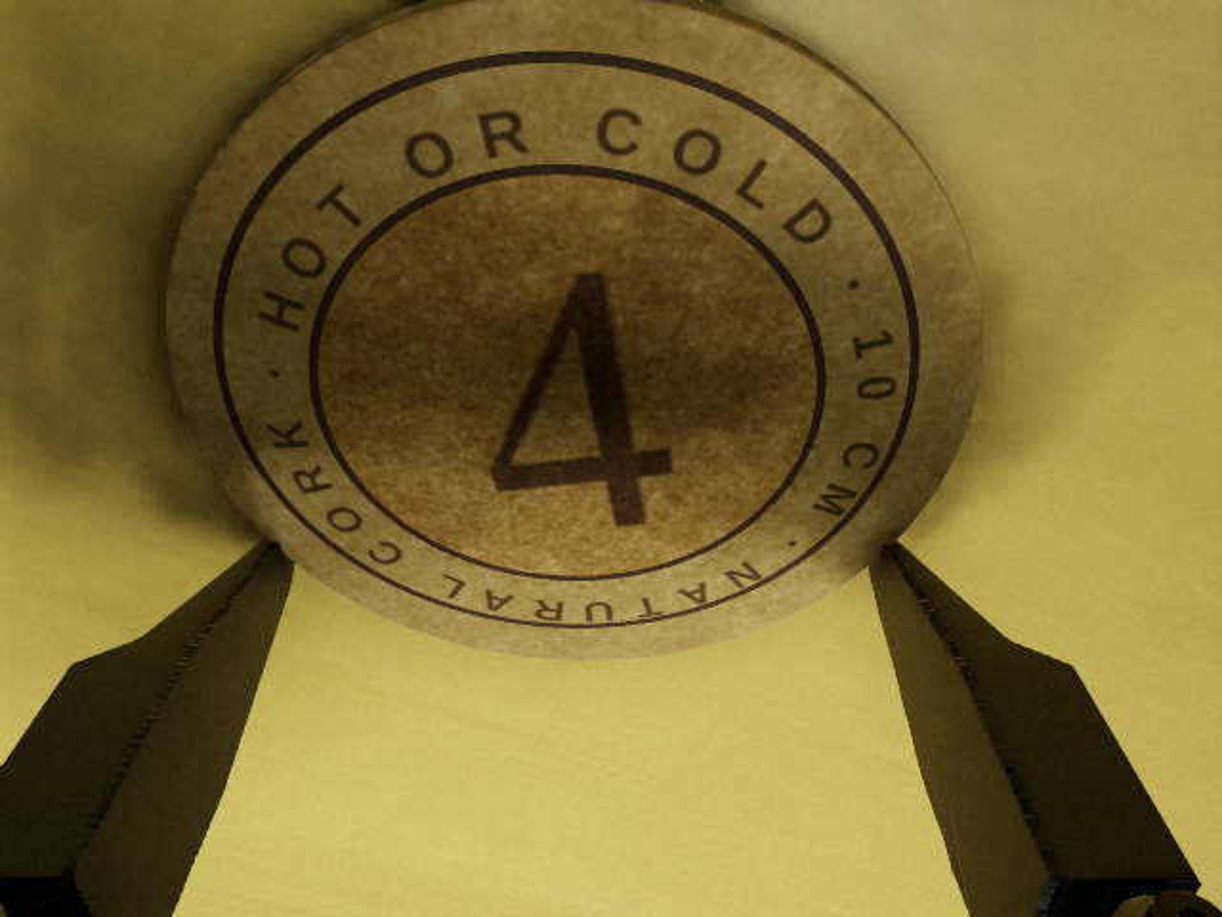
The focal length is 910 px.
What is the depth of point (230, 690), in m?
0.113
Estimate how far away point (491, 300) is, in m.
0.104
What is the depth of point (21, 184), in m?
0.100
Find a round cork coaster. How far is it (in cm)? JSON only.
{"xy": [596, 230], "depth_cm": 9.8}
